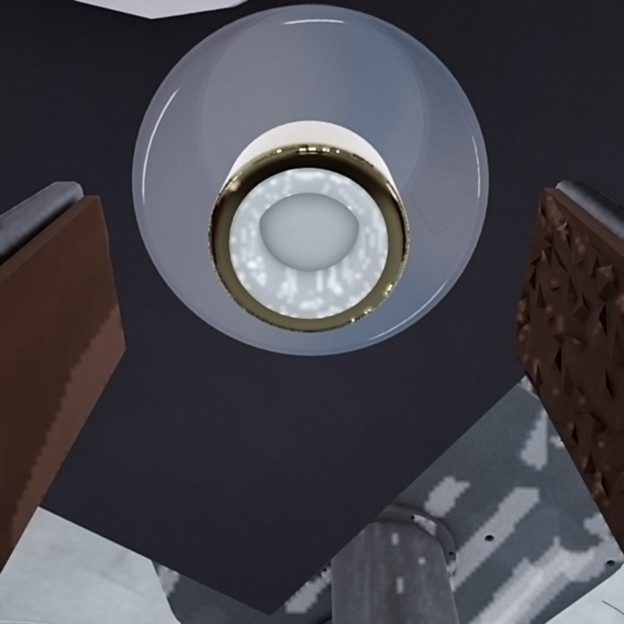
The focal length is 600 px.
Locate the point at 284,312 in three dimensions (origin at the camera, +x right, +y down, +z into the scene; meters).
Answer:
(-0.004, 0.000, 0.097)

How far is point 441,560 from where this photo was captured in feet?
2.586

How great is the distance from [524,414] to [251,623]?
52.9cm

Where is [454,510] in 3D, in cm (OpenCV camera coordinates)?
(19.1, 26.8, 81.2)

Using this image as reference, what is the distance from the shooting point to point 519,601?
0.894 m

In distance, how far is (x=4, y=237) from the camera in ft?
0.207

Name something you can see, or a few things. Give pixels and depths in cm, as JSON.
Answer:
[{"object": "translucent blue-grey bottle", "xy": [262, 170], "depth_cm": 8.8}]

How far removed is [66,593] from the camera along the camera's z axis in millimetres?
1441

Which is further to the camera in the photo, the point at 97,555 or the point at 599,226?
the point at 97,555

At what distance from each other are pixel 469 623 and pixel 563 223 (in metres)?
0.996

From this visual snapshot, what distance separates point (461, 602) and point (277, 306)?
938 mm

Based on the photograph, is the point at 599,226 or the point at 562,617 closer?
the point at 599,226

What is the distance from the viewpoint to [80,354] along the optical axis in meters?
0.075

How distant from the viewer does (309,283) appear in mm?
102

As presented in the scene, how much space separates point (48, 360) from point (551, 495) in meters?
0.843

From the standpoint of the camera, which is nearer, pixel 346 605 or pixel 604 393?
pixel 604 393

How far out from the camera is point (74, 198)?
7.9 centimetres

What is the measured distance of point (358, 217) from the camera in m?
0.090
